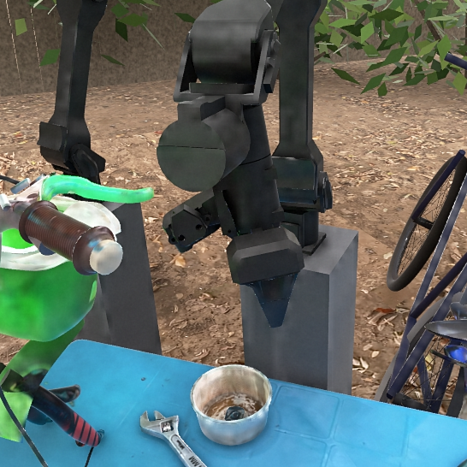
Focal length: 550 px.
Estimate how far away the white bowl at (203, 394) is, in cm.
76.7
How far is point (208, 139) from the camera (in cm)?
41.2
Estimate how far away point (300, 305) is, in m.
0.79
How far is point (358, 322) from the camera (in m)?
2.12
